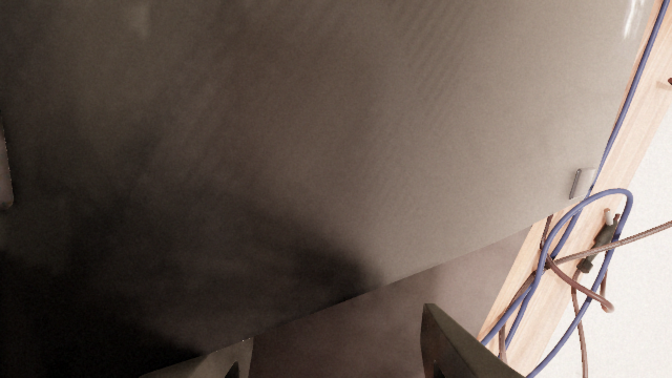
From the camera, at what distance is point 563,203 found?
0.177 meters

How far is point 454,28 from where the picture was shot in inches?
3.56

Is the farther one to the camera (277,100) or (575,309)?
(575,309)

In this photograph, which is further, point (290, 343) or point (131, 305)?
point (290, 343)

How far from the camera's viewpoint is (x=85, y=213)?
2.10 inches

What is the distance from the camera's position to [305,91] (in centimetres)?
7.0

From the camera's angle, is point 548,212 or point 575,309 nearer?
point 548,212

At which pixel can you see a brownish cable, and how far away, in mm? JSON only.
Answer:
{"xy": [584, 290], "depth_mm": 237}

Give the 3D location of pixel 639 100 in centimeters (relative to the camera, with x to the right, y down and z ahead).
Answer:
(23.7, -6.9, 29.9)

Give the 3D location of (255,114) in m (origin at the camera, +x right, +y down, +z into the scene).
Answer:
(-0.014, -0.013, 0.065)

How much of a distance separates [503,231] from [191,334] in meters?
0.116

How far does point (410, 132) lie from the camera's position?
0.092 m

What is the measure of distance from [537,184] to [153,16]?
0.144m

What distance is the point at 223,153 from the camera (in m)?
0.063

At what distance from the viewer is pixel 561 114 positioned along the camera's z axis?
0.144 m

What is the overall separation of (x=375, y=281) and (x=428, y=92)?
50mm

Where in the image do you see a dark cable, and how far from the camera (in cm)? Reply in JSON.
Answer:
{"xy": [603, 233], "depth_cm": 33.2}

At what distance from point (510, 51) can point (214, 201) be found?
0.302 ft

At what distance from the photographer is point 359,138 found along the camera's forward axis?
0.082 m

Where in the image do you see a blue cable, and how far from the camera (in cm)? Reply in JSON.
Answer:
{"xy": [542, 257], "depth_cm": 25.2}
